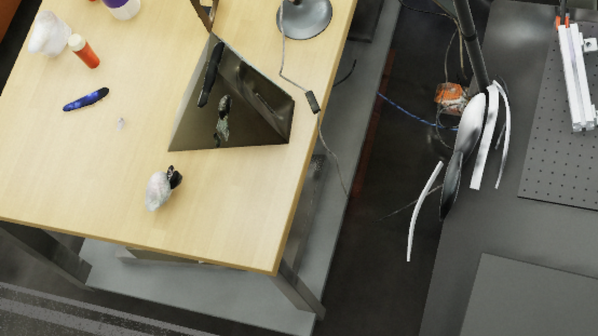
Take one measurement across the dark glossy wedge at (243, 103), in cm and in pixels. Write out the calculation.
Real span ≈ 26.2 cm
Edges: (185, 90), (293, 114)
Apparent span = √((293 − 185)² + (114 − 90)²) = 111 px
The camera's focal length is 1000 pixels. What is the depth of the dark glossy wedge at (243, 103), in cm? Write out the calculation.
Depth = focal length × real span / apparent span = 1000 × 26.2 / 111 = 236.0 cm
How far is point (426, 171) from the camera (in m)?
3.03
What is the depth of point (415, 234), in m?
2.94
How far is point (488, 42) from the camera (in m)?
2.36
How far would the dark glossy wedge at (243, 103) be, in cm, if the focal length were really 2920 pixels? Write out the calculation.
Depth = focal length × real span / apparent span = 2920 × 26.2 / 111 = 689.2 cm
